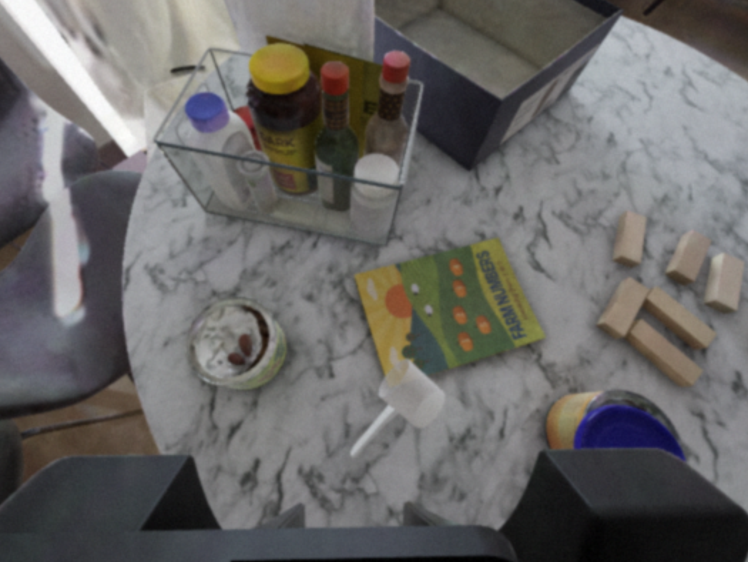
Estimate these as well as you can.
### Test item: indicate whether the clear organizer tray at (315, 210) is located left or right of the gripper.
Left, no doubt.

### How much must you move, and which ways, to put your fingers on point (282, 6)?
2.6 inches to the left, 11.9 inches up and 10.9 inches forward in the gripper frame.

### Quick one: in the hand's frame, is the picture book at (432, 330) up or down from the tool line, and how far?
In the gripper's own frame, the vertical correction needed to align with the picture book at (432, 330) is 1.1 inches down.

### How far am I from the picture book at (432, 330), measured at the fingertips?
Looks like 10.1 inches.

